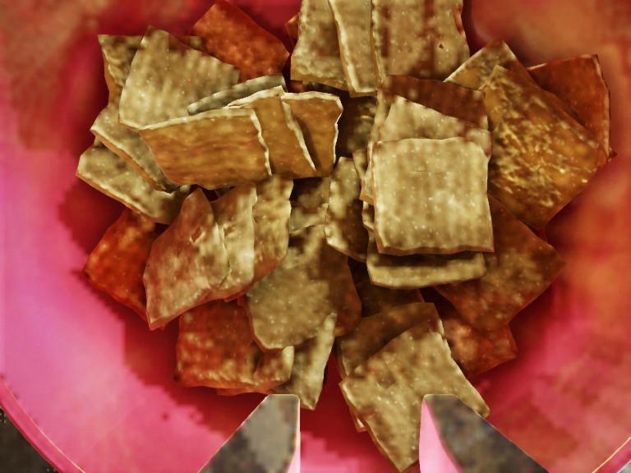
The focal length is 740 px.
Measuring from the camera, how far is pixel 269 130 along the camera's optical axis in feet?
0.41

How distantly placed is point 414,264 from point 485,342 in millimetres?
24

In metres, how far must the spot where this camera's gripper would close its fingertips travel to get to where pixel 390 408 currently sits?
0.03

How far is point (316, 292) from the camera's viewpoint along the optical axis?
132 mm

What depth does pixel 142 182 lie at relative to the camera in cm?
13.6

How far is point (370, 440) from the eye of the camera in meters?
0.14

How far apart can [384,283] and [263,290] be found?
0.02 m

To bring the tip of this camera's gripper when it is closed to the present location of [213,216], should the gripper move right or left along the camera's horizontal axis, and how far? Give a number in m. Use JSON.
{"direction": "left", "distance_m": 0.024}

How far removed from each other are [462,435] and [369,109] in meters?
0.07

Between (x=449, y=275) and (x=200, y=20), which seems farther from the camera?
(x=200, y=20)

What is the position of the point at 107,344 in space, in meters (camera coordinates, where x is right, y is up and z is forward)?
(-0.038, -0.020, 0.136)

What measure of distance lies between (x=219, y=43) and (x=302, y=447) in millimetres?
79

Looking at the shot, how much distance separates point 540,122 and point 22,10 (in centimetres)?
9.0

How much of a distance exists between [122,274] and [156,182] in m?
0.02

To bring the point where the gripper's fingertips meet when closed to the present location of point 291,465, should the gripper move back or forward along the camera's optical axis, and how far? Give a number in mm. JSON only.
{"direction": "back", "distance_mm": 21}

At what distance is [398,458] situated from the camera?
129 millimetres

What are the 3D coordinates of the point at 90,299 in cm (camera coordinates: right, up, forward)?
(-4.2, -1.2, 13.9)

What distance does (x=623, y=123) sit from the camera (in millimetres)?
132

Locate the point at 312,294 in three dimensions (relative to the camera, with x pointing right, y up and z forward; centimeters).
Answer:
(-0.1, -1.0, 13.3)

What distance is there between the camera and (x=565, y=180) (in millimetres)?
135

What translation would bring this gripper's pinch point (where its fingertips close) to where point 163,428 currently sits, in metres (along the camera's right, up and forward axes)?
(-0.032, -0.008, 0.031)

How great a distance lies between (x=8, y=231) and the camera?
12.3cm

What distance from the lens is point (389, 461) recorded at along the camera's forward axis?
0.424ft
